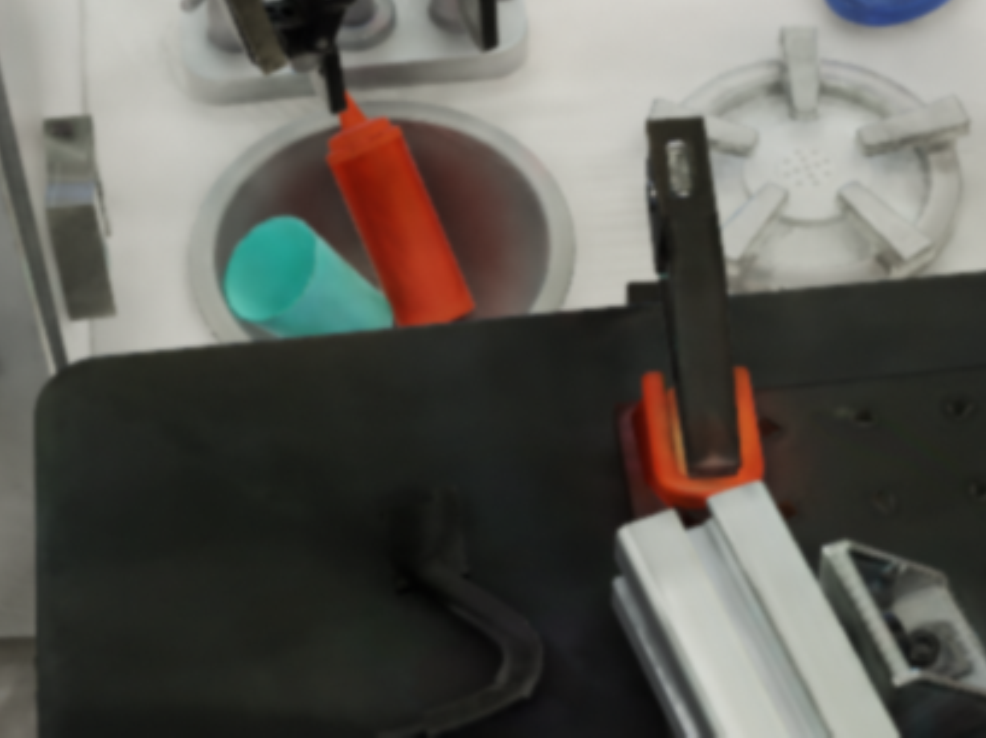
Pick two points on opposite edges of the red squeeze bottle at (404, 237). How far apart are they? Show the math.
Real span ≈ 3.4 cm
Endpoints: (366, 253), (438, 223)
Apparent span = √((438 - 366)² + (253 - 223)²) = 78 px
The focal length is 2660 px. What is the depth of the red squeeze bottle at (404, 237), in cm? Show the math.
Distance = focal length × real span / apparent span = 2660 × 3.4 / 78 = 115.9 cm
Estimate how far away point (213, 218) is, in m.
1.15
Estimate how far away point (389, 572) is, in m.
0.68
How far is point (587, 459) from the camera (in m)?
0.70
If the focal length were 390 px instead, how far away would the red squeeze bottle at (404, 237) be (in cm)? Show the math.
Distance = focal length × real span / apparent span = 390 × 3.4 / 78 = 17.0 cm
